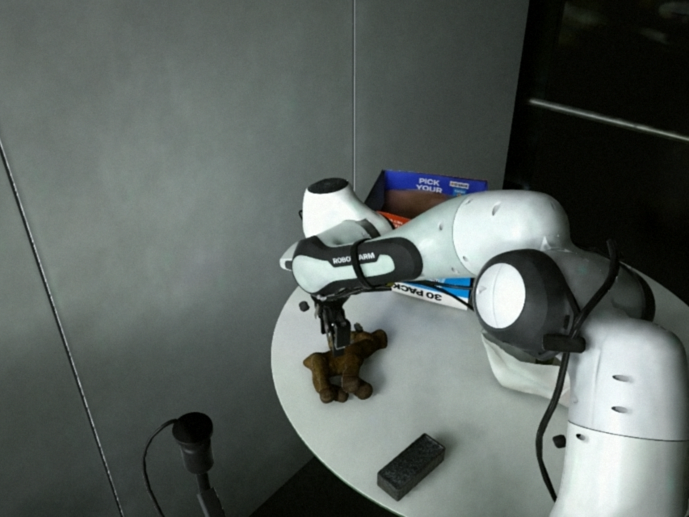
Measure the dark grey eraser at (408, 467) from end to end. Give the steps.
Actual span ≈ 13.0 cm
Endpoints: (383, 491), (437, 441)
Span in pixels = √((437 − 383)² + (491 − 441)²) = 74 px
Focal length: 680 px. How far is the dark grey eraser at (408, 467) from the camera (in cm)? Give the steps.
Depth = focal length × actual span ÷ span in pixels = 680 × 13.0 ÷ 74 = 119.5 cm
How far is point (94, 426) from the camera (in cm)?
163.1
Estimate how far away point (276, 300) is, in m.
1.982
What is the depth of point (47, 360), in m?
1.454
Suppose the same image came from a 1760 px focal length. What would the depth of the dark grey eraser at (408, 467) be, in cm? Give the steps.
Depth = focal length × actual span ÷ span in pixels = 1760 × 13.0 ÷ 74 = 309.2 cm
